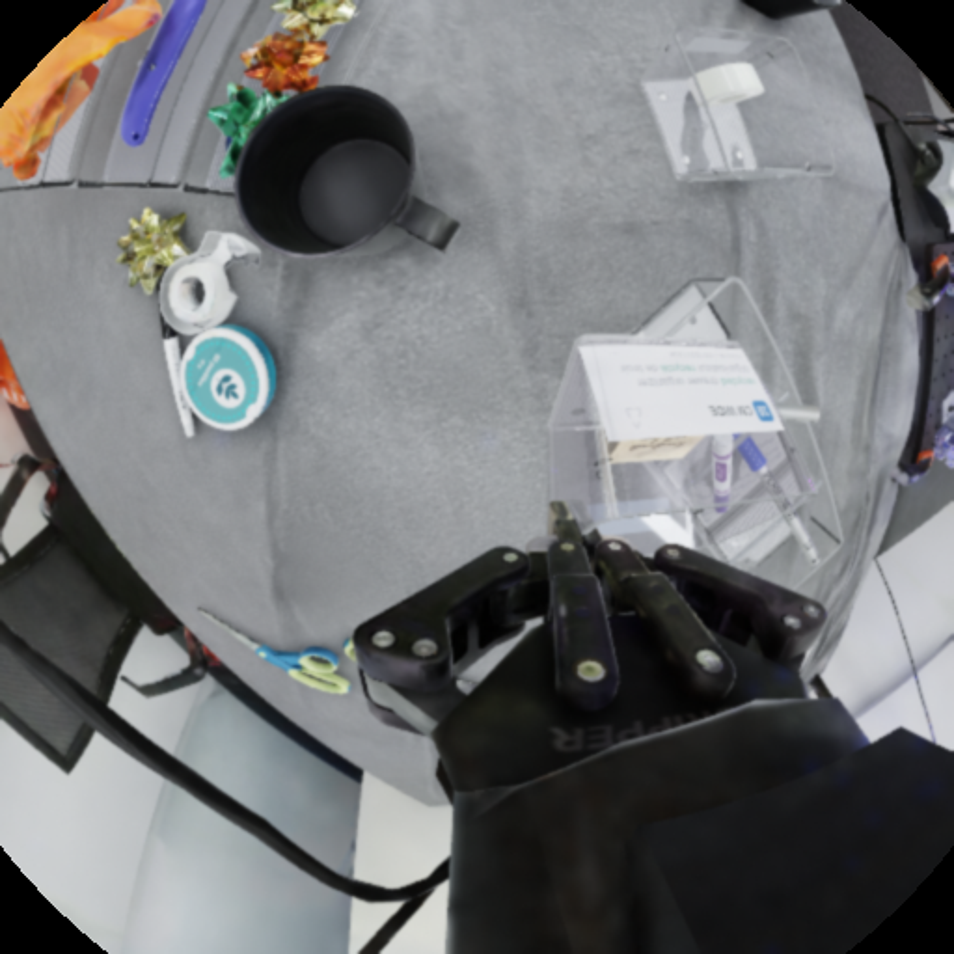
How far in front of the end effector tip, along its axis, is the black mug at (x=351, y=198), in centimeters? 7.9 cm ahead.
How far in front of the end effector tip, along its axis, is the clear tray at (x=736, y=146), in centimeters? 11.3 cm ahead.
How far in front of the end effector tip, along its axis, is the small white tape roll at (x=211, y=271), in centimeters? 9.3 cm ahead.
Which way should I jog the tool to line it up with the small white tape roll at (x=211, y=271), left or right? Should be left.
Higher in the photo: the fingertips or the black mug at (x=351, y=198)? The black mug at (x=351, y=198) is higher in the photo.
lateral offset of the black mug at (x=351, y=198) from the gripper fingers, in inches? For the black mug at (x=351, y=198): 4.4 in to the left.
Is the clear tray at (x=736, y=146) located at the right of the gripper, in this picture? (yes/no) Yes.
